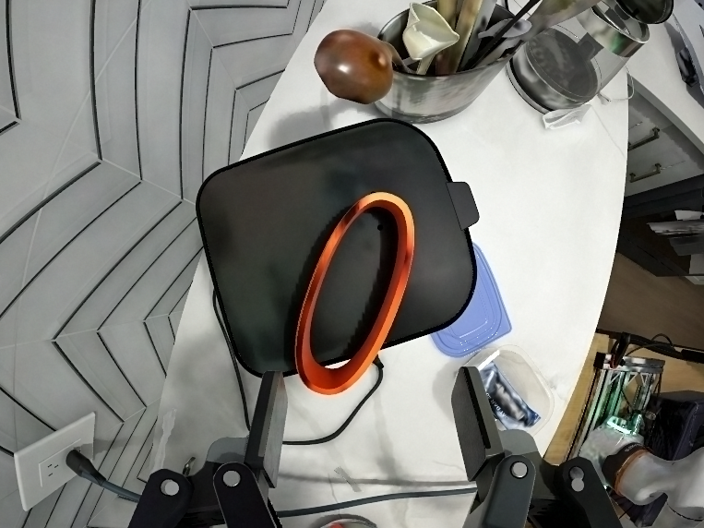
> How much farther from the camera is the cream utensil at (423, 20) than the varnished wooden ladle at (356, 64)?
6.7 cm
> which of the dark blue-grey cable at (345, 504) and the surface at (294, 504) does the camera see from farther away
the surface at (294, 504)
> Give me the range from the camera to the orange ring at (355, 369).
16.8 cm
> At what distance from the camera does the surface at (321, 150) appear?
19.6 cm
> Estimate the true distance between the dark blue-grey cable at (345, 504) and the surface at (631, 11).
75.8 cm
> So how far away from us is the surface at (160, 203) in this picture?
29.9 cm
